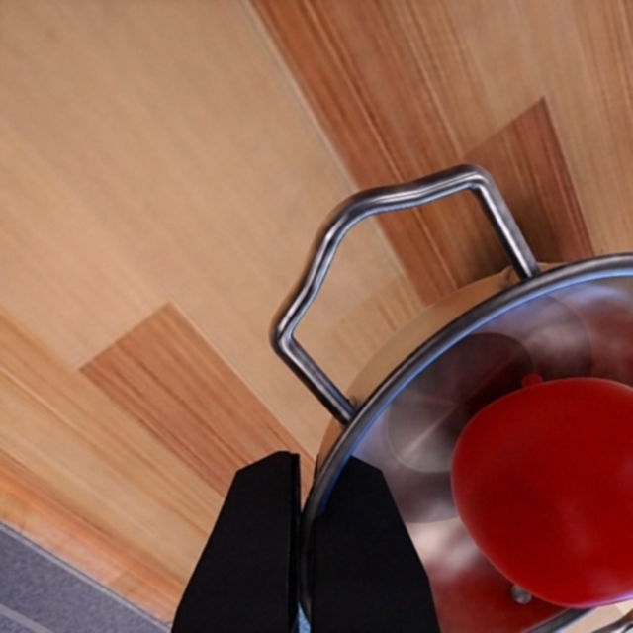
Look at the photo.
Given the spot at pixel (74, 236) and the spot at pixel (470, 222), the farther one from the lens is the spot at pixel (470, 222).
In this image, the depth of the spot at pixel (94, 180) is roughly 156 mm.
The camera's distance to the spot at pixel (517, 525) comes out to 116 mm.
